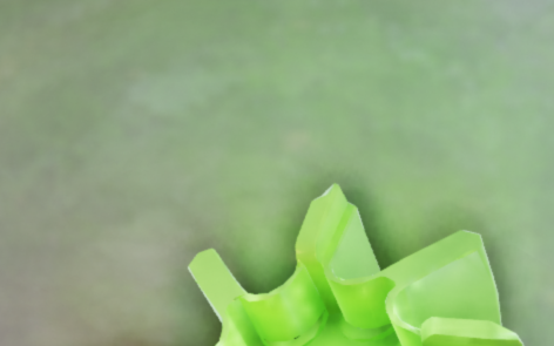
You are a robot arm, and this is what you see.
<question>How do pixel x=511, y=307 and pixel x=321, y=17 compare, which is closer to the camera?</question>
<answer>Pixel x=321, y=17.</answer>
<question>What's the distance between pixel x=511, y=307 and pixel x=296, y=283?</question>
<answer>About 0.040 metres.</answer>
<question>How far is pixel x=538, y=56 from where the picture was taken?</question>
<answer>About 0.132 metres.</answer>
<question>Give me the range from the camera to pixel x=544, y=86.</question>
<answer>About 0.137 metres.</answer>
